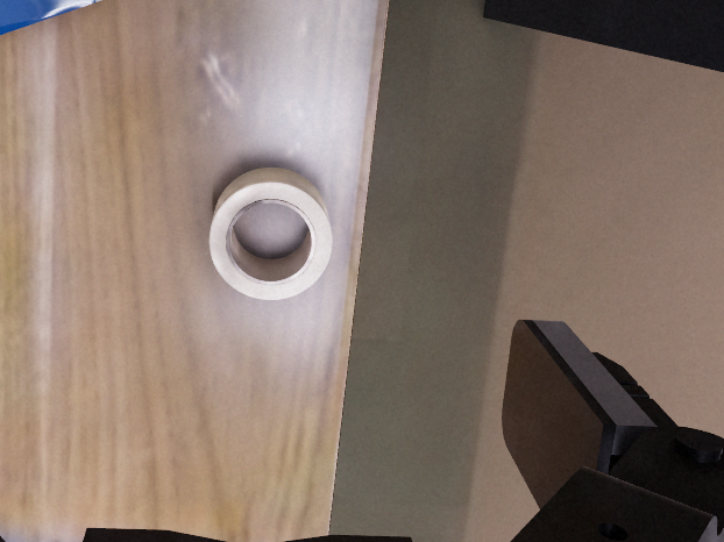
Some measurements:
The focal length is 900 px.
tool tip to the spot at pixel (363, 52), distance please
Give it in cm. 16.6 centimetres
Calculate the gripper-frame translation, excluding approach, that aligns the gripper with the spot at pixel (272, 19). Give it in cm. 0.8 centimetres to the right, 4.5 centimetres up
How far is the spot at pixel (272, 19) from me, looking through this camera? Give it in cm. 29.3 centimetres
